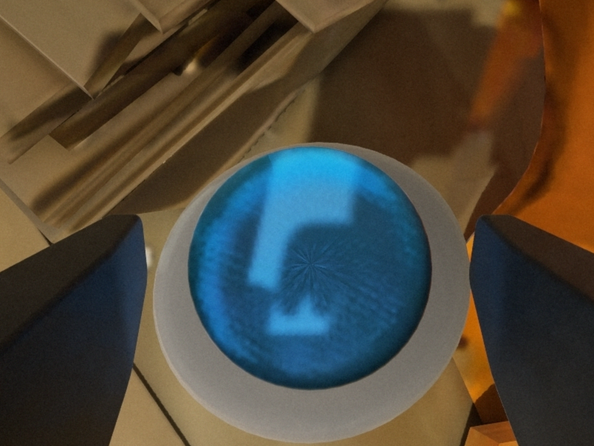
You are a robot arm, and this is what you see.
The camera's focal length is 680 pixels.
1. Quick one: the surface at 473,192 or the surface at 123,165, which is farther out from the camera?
surface at 473,192
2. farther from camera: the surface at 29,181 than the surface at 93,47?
yes
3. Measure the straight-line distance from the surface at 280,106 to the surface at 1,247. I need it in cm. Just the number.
14.4
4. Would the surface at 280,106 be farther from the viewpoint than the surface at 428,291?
yes
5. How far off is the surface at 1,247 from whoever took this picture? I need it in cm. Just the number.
31.0
